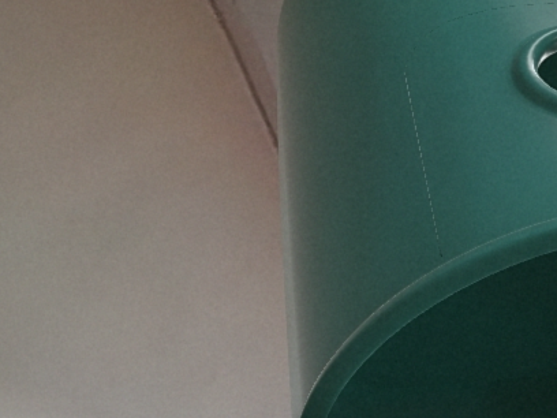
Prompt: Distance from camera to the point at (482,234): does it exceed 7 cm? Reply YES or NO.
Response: YES.

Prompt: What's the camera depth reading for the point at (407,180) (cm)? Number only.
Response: 14.7

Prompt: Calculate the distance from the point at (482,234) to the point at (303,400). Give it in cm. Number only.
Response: 4.4

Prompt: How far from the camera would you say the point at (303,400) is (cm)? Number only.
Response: 15.3

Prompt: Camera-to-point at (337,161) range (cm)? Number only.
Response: 16.7

